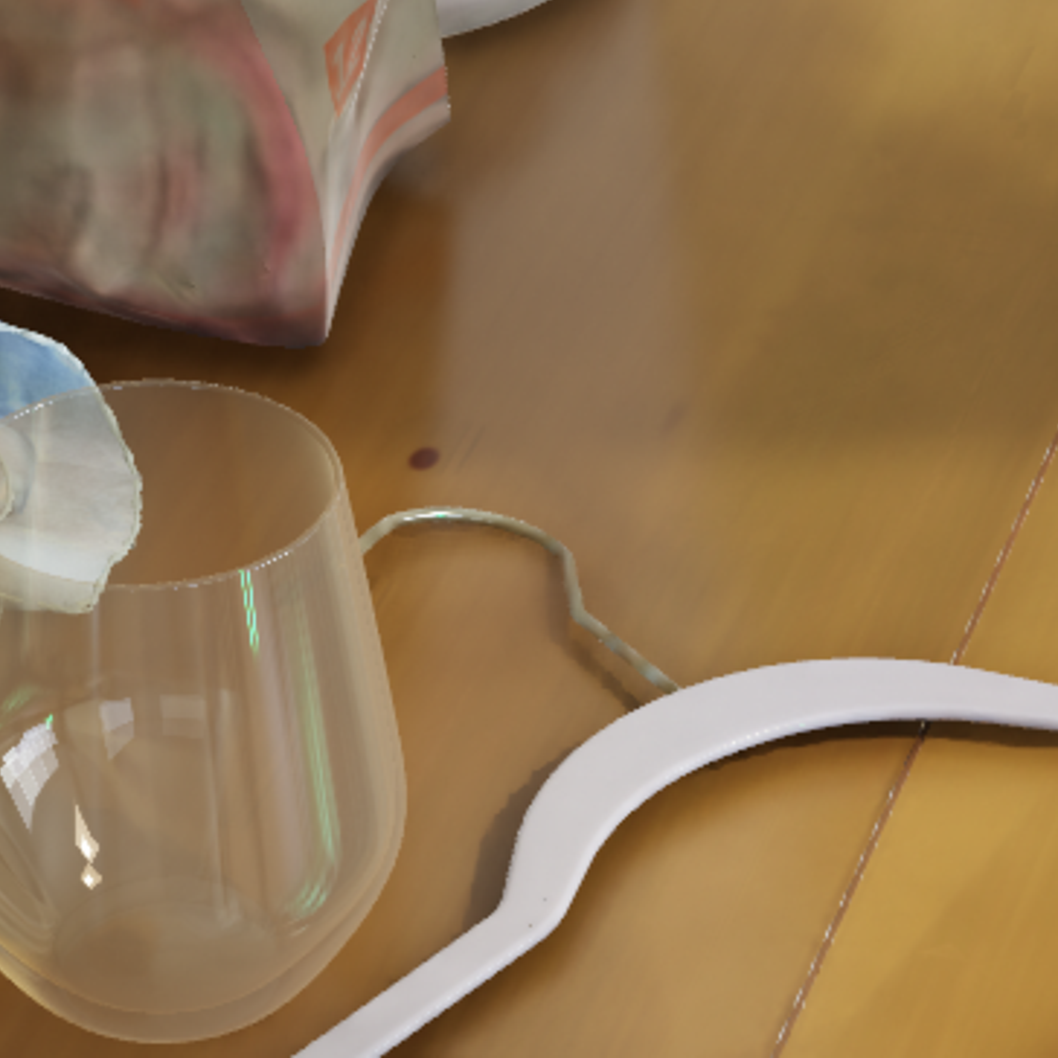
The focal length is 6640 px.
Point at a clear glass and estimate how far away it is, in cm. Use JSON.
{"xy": [222, 620], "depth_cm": 116.7}
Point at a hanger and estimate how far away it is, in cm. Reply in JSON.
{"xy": [513, 928], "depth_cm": 124.8}
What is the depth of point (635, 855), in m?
1.281
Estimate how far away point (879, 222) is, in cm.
149.0
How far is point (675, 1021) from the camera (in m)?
1.237
